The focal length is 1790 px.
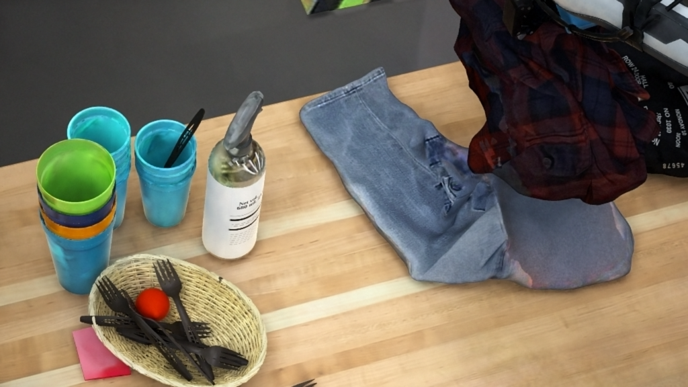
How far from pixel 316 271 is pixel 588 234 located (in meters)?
0.355

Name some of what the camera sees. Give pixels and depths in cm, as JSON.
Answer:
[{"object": "blue jeans", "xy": [461, 211], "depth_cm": 227.5}, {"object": "green cup", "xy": [65, 169], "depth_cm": 212.5}, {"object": "dark fork", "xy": [135, 310], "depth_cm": 218.9}, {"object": "spray bottle", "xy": [236, 202], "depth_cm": 217.0}, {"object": "dark red plaid shirt", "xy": [562, 150], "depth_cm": 209.2}]

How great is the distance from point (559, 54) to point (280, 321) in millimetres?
489

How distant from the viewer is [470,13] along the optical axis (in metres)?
2.132

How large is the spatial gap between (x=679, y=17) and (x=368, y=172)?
0.691 m

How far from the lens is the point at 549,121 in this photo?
2.091m

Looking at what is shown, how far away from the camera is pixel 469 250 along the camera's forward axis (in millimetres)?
2258

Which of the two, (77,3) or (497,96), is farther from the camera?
(77,3)

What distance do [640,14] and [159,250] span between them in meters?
0.784

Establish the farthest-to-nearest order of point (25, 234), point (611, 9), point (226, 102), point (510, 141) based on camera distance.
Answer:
point (226, 102)
point (25, 234)
point (510, 141)
point (611, 9)

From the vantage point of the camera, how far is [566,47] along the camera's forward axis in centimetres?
207.9

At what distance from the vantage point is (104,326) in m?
2.162

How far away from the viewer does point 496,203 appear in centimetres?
224.6

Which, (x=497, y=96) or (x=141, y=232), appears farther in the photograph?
(x=141, y=232)

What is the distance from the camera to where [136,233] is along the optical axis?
90.48 inches

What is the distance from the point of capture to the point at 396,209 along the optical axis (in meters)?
2.326

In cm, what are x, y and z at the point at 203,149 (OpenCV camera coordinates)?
(-18.6, -5.8, 238.0)

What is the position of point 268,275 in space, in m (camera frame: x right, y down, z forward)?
(-0.096, 0.105, 2.281)
